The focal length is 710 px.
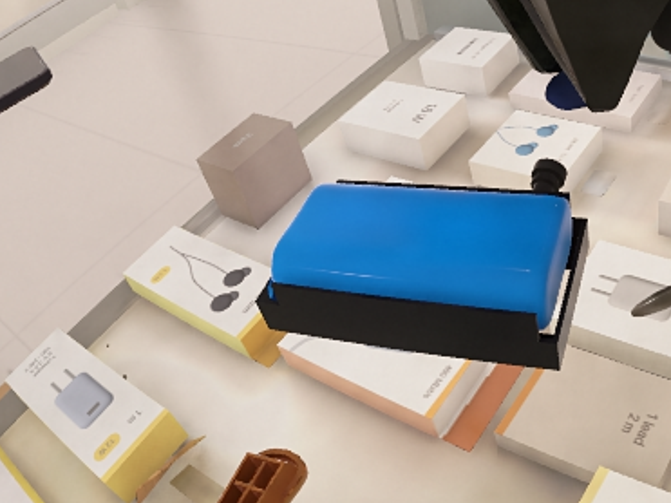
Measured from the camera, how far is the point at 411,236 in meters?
0.163

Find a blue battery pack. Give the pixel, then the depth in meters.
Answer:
(387, 241), 0.164 meters

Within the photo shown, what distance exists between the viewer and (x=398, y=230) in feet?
0.545

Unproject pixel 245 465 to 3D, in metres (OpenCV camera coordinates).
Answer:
(-0.020, 0.046, 0.148)

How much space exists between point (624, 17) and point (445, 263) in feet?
0.330

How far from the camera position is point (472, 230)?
0.521ft

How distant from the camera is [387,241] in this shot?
0.538ft

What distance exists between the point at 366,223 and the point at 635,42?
0.352 ft

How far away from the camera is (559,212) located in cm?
15.6

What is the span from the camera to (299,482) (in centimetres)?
14.5

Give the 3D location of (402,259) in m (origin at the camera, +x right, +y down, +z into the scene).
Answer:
(0.015, 0.002, 0.159)

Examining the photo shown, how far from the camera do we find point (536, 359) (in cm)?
15.1

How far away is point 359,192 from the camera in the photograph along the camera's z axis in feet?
0.594

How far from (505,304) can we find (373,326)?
0.112ft

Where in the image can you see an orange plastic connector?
[248, 494]

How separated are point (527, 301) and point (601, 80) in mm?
100
